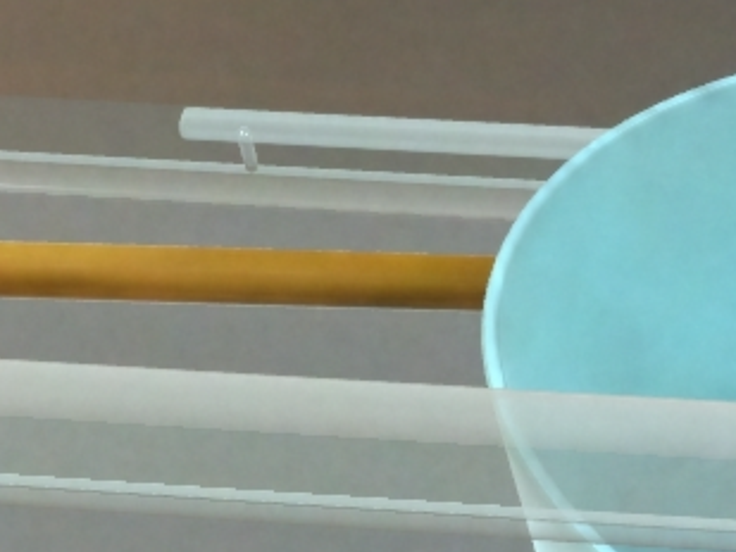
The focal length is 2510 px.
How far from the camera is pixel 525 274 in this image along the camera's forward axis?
272mm

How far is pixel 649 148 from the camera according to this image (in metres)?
0.292

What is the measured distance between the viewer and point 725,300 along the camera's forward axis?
306 millimetres

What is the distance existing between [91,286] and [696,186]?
3.45 inches

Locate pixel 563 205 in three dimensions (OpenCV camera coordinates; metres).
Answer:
(0.022, -0.008, 0.281)

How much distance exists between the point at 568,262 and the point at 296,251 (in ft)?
0.216

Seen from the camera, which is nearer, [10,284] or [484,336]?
[484,336]

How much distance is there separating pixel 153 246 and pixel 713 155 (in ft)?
0.272

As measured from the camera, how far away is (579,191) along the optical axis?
0.284 m

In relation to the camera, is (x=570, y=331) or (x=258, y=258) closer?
(x=570, y=331)

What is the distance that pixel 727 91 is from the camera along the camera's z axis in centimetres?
29.7

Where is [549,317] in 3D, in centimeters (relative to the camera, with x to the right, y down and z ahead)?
(2.0, 0.5, 27.9)

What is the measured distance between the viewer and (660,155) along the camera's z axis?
0.964ft

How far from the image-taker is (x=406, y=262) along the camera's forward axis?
1.110 feet

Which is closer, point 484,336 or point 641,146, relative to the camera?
point 484,336

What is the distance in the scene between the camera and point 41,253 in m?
0.340

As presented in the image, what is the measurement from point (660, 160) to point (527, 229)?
0.028 meters
